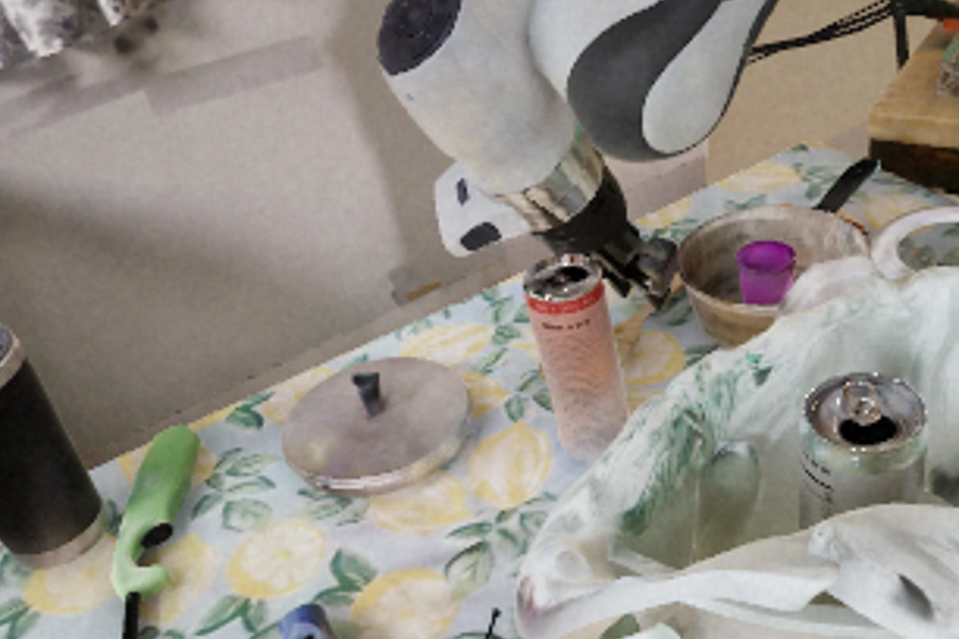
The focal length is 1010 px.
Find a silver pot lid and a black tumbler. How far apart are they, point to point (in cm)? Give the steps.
Silver pot lid: pixel (368, 443), depth: about 77.7 cm
Black tumbler: pixel (1, 418), depth: about 66.3 cm
Offset across the image: about 21.5 cm
Depth offset = 77.7 - 66.3 = 11.4 cm
Total distance = sqrt(offset across the image^2 + depth offset^2) = sqrt(21.5^2 + 11.4^2) = 24.3 cm
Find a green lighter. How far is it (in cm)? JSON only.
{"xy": [170, 487], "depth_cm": 77.0}
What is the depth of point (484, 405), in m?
0.832
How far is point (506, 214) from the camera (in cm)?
70.6
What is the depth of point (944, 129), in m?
0.989
